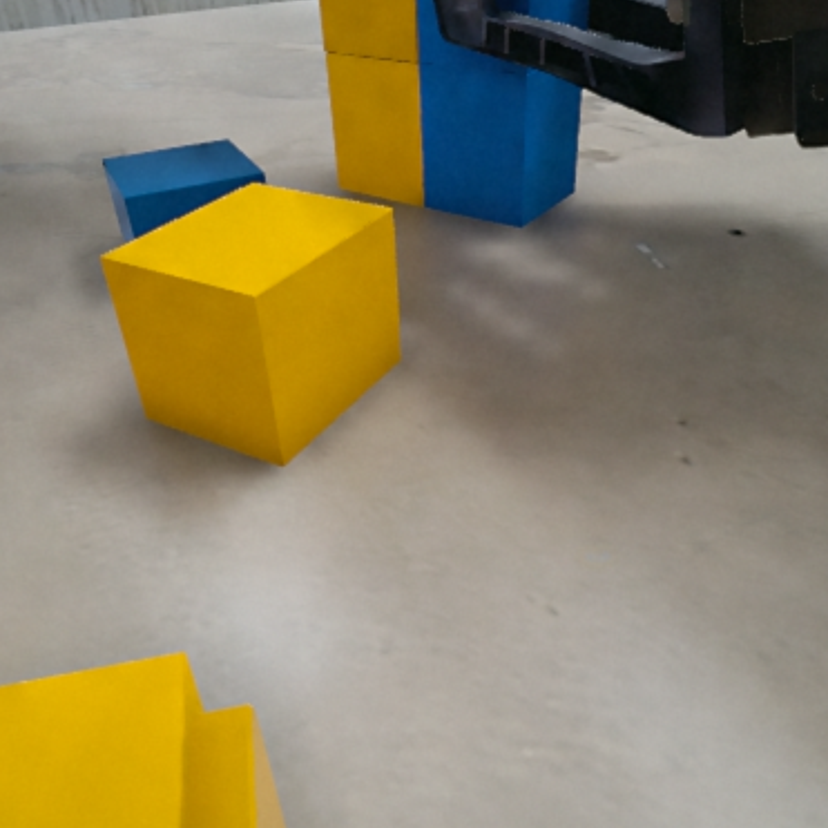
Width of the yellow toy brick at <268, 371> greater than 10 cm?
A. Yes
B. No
B
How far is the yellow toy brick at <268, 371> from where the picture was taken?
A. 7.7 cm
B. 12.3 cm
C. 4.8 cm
B
